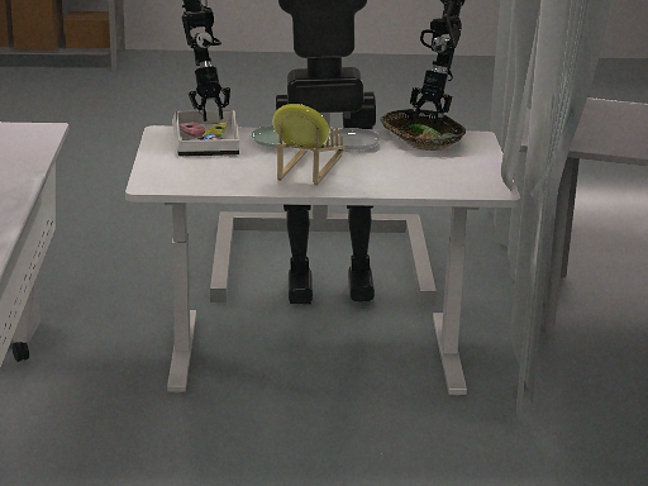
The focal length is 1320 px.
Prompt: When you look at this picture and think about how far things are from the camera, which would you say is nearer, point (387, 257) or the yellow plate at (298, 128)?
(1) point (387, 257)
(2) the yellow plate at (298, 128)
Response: 2

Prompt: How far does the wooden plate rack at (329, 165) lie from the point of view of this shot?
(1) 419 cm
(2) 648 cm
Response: 1

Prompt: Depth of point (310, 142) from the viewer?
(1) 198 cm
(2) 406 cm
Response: 2

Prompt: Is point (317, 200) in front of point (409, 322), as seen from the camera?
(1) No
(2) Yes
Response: 2

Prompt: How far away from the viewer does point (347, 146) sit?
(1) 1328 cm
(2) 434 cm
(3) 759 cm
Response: 2

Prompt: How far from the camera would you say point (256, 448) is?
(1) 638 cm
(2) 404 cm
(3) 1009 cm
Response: 2

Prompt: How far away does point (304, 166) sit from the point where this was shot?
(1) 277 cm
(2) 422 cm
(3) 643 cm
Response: 2

